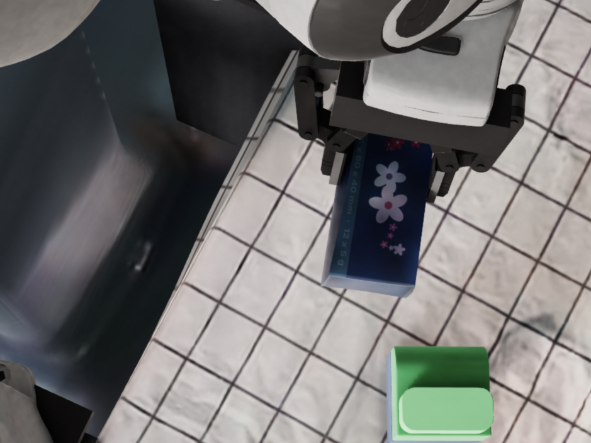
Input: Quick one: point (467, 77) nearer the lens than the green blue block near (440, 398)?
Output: Yes.
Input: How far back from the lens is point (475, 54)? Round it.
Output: Approx. 27 inches.
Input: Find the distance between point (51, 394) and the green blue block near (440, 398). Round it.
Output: Approx. 11 inches.
